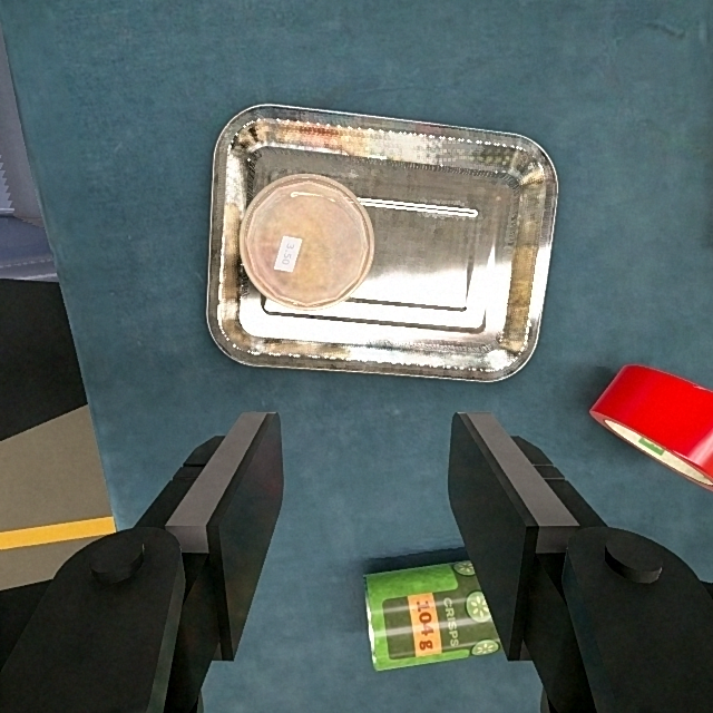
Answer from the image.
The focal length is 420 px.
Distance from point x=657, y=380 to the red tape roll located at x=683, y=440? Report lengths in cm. My estimate is 4.2 centimetres.
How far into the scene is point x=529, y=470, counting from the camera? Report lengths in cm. Roughly 6.3 centimetres.
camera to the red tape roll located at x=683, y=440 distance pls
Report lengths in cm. 26.9 centimetres from the camera.
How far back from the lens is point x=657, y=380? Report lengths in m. It's 0.289 metres away.
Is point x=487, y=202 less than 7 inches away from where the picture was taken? nope
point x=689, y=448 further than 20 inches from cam nope
